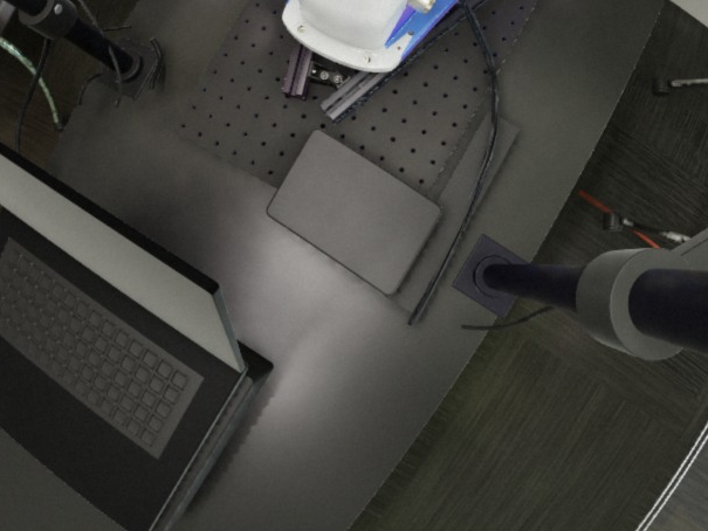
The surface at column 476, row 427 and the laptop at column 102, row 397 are 39 inches apart.
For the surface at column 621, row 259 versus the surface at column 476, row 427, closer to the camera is the surface at column 621, row 259.
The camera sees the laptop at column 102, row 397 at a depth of 21 inches.
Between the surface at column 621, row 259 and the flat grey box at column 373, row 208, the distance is 15 inches.
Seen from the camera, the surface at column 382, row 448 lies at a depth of 24 inches.
